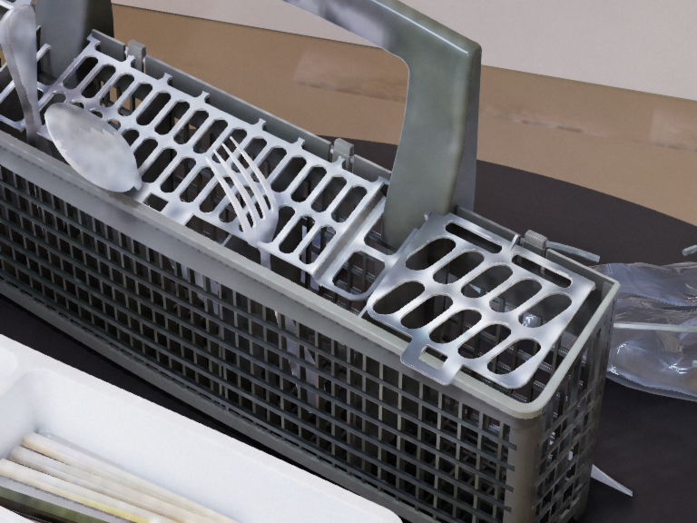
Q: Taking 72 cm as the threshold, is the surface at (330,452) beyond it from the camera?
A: yes
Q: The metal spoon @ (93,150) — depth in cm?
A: 95.4 cm
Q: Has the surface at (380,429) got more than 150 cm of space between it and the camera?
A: no
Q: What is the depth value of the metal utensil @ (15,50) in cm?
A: 95.4 cm
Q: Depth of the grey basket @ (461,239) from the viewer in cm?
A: 93.9 cm
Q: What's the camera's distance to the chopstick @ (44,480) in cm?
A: 99.9 cm
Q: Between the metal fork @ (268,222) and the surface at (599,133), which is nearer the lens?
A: the metal fork @ (268,222)
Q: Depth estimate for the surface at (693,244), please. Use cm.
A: 118.0 cm
